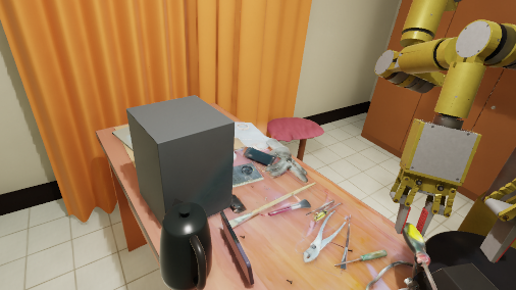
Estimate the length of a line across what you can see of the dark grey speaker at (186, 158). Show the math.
Actual span ≈ 27.5 cm
Endpoints: (135, 167), (233, 151)
Apparent span = √((233 - 135)² + (167 - 151)²) = 99 px
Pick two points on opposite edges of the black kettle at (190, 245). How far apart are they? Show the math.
Actual span ≈ 10.5 cm
Endpoints: (160, 245), (211, 245)
Apparent span = 211 - 160 = 51 px
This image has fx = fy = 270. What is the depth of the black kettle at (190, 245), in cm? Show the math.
Distance from the camera = focal length · actual span / apparent span = 270 · 10.5 / 51 = 55.6 cm
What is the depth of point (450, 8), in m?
0.83
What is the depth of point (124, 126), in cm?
115.1
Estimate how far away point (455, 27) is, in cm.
184.6
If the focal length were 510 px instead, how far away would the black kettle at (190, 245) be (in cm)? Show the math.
Distance from the camera = focal length · actual span / apparent span = 510 · 10.5 / 51 = 105.0 cm
